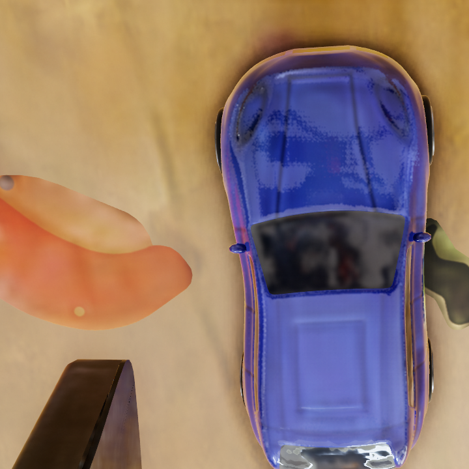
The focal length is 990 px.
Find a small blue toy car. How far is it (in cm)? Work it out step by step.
Location: (341, 185)
Opposite edges: (239, 256), (423, 256)
Apparent size = 423 - 239 = 184 px
Real size ≈ 2.9 cm
Depth = focal length * real size / apparent size = 990 * 2.9 / 184 = 15.6 cm
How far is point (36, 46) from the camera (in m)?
0.159
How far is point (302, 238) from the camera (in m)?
0.148
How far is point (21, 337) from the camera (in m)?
0.177
